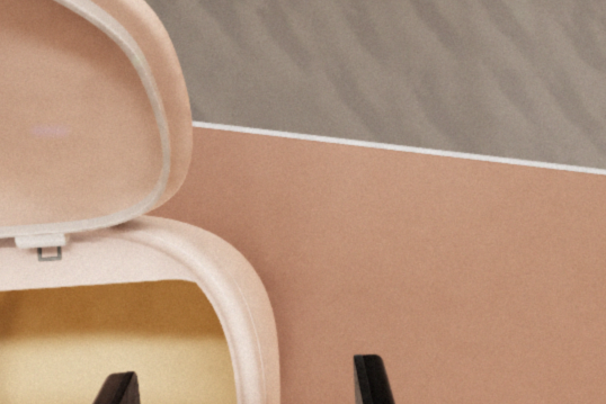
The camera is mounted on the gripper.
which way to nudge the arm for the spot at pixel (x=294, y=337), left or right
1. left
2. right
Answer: 2.
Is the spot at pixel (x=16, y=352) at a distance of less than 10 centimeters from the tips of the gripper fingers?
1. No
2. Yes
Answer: 1.
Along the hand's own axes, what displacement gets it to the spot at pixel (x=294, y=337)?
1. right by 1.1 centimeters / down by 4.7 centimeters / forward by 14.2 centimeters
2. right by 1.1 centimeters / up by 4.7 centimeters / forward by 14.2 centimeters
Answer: 1.
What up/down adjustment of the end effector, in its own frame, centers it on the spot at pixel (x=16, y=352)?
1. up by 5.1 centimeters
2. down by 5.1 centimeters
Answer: 2.
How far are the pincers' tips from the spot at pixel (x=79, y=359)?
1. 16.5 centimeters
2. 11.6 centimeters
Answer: 1.
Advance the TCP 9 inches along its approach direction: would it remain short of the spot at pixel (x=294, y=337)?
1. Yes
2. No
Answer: 2.
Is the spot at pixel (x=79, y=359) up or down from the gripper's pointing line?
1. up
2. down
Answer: 2.
